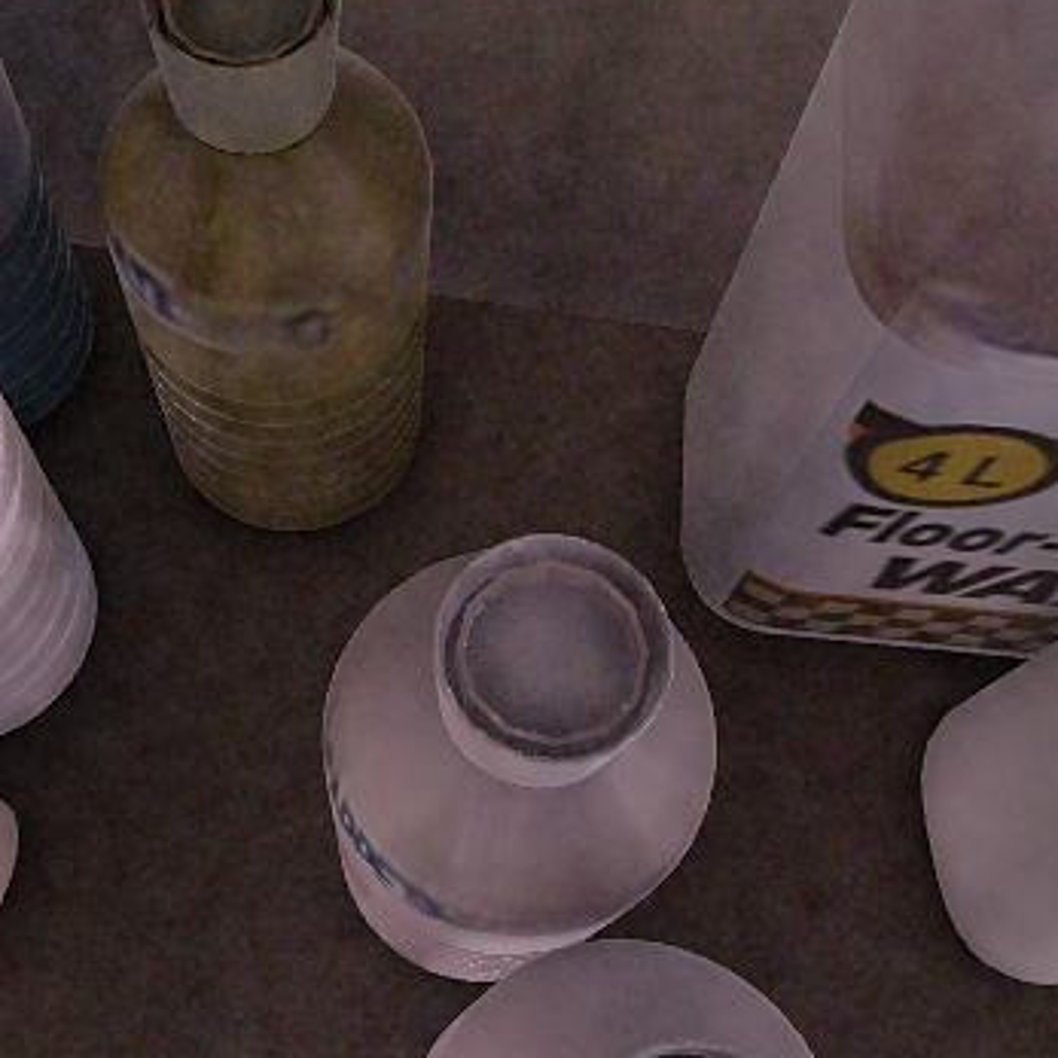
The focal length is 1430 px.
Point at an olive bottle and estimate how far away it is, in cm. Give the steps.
Pixel: (324, 248)
Opposite edges: (130, 310), (426, 276)
Size in pixels = sqrt((426 - 130)^2 + (310 - 276)^2) = 298 px
True size ≈ 7.8 cm
Depth = focal length * true size / size in pixels = 1430 * 7.8 / 298 = 37.4 cm
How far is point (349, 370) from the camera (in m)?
0.38
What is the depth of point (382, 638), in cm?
30.9
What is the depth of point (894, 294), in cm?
28.1
